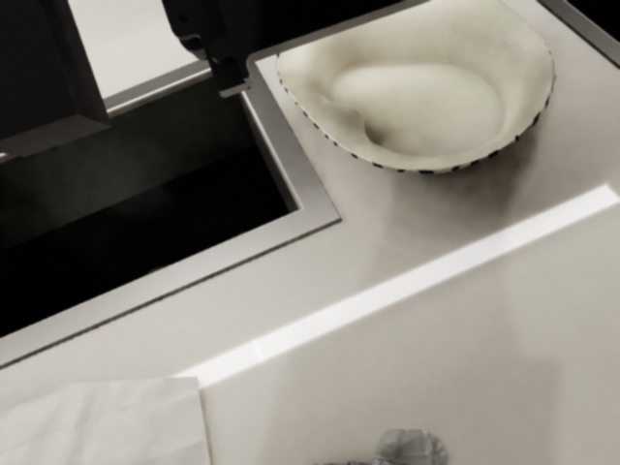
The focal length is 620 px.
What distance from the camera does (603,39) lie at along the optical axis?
1.236ft

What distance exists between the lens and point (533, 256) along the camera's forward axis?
30.1cm

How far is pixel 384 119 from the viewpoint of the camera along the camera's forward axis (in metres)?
0.372

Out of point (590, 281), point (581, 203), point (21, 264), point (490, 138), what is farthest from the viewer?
point (21, 264)

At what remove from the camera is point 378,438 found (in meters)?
0.264

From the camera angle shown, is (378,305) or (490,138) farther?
(490,138)

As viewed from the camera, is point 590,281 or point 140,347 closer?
point 590,281

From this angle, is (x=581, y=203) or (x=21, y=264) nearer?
(x=581, y=203)

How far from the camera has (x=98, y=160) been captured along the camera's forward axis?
457 millimetres

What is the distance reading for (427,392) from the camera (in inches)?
10.70

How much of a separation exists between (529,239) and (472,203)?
1.40 inches

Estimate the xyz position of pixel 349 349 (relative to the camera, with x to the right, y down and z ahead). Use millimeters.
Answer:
(18, 55, 291)

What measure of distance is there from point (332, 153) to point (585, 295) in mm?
159

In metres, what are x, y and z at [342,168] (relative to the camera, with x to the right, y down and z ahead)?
(0.019, -0.037, 0.360)

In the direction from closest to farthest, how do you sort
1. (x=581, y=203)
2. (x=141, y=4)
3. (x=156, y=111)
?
(x=581, y=203), (x=156, y=111), (x=141, y=4)

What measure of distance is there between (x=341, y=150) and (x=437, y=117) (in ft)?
0.195

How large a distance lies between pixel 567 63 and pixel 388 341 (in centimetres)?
21.0

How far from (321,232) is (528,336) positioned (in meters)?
0.117

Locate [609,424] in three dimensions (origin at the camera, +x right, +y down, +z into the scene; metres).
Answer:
(0.120, 0.077, 0.249)

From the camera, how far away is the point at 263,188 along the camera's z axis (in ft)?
1.979

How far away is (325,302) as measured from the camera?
30.9cm

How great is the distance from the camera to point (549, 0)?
1.338 feet

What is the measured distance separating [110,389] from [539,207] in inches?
9.09
